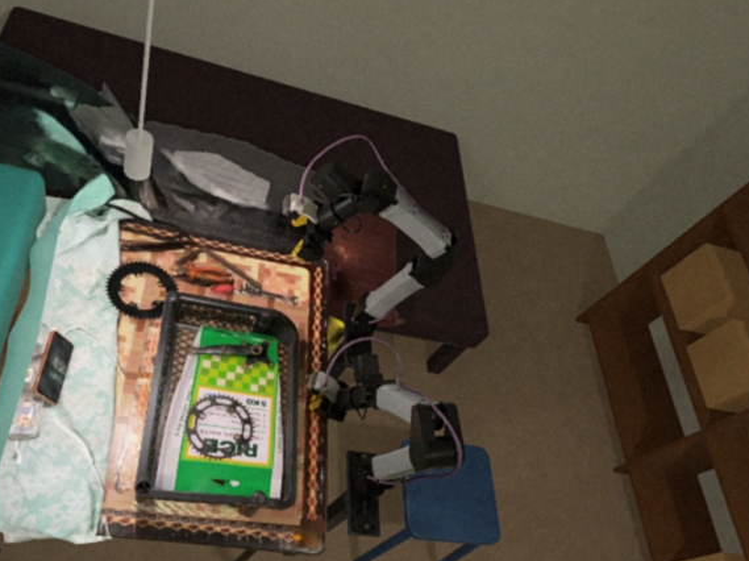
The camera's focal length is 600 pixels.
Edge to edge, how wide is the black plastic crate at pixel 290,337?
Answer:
0.36 m.
